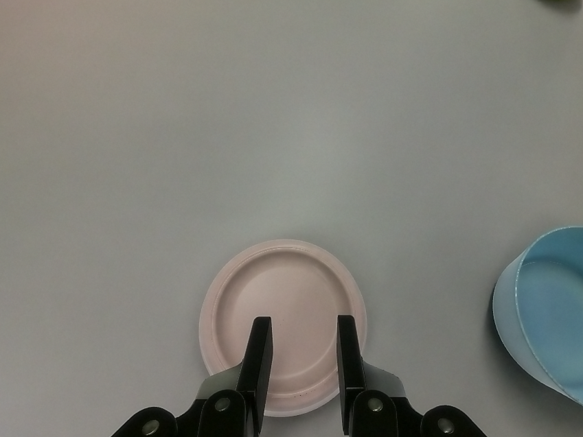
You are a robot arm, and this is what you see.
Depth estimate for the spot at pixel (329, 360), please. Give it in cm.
17.8 centimetres
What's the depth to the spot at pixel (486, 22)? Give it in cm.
34.6 centimetres
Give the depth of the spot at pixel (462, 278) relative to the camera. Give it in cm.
24.3 centimetres
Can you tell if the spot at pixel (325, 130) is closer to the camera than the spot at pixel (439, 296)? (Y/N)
N
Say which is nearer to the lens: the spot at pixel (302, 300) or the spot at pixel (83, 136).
the spot at pixel (302, 300)
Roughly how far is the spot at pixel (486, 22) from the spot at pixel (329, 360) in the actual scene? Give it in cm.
39.8 centimetres
